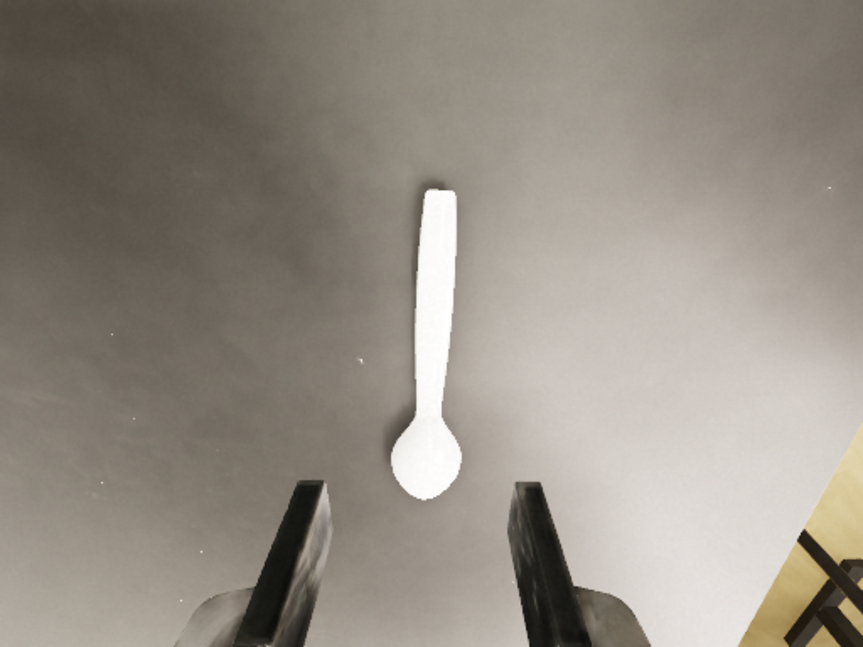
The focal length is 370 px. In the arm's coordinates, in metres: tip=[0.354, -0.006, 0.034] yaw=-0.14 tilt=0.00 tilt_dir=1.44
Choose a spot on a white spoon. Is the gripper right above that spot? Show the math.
White spoon: pixel (418, 449)
Spot straight below the gripper: (422, 386)
Error right in the image ≈ -0.002 m
Error up in the image ≈ -0.027 m
Image right, in the arm's axes = (cos(yaw), sin(yaw)) = (cos(-0.14), sin(-0.14)) = (0.990, -0.140)
Image up, in the arm's axes = (-sin(yaw), cos(yaw)) = (0.140, 0.990)
Move = error right × image right + error up × image up = -0.002 × (0.990, -0.140) + (-0.027) × (0.140, 0.990) = (-0.006, -0.026) m
Target = tip + move = (0.354, -0.006) + (-0.006, -0.026) = (0.348, -0.032) m
Distance to move = √((-0.006)² + (-0.026)²) = 0.027 m
Lined up (within 0.02 m)? 0.027 ≥ 0.02, so no
